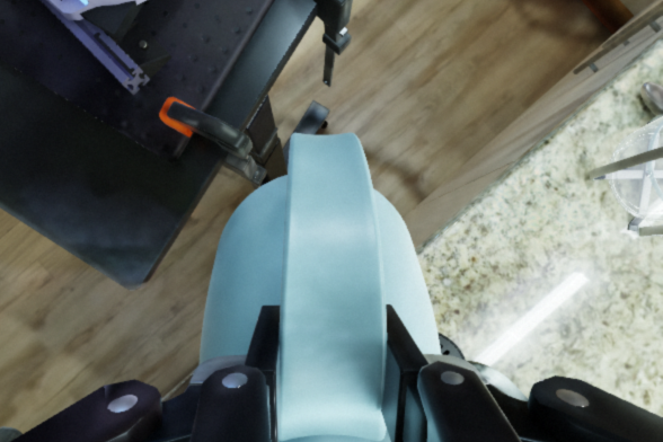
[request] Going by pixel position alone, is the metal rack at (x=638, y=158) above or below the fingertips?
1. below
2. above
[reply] 2.
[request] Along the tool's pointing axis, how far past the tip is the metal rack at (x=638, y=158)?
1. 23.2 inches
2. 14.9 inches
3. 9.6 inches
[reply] 3.
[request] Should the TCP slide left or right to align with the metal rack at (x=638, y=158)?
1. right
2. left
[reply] 1.
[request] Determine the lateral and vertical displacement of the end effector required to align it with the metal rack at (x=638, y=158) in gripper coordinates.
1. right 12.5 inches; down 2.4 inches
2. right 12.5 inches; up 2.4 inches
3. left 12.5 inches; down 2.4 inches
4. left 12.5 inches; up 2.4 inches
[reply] 2.
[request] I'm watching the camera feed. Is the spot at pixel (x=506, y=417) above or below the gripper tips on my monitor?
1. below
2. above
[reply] 1.
